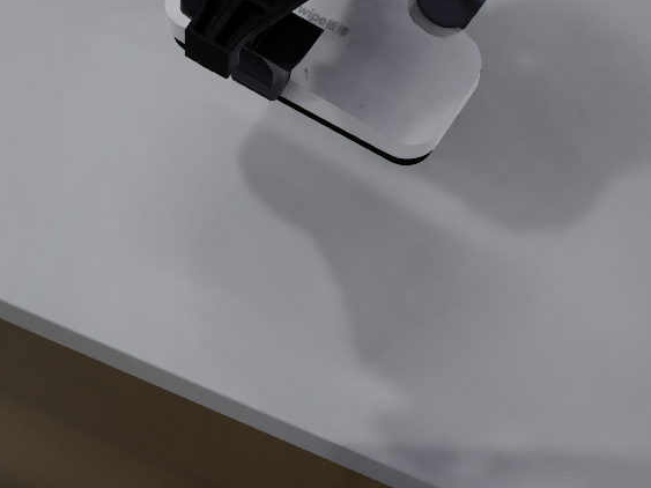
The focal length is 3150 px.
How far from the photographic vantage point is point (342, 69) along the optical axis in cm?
128.3

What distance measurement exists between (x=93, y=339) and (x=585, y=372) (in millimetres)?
206

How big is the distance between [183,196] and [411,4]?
0.19 m

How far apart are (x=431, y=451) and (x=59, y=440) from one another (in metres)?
0.86

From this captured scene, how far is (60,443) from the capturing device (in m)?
2.13

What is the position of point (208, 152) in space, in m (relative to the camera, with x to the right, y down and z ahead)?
(-0.050, -0.040, 1.358)

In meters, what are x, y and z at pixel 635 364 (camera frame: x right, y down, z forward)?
(0.130, 0.051, 1.322)

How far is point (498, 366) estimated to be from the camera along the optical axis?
4.326 ft

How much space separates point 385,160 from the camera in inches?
53.54

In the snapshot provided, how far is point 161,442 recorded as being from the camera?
2130 mm

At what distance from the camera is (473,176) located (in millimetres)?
1358

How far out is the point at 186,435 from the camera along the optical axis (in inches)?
83.99

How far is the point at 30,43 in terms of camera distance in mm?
1378

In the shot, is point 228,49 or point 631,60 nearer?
point 228,49

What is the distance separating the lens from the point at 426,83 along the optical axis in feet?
4.22

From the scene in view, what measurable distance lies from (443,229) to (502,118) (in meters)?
0.06

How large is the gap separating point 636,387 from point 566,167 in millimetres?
107

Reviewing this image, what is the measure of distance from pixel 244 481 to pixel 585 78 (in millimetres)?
791

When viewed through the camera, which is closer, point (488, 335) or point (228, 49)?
point (228, 49)

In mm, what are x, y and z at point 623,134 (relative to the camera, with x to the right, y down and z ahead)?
(130, -47, 1371)
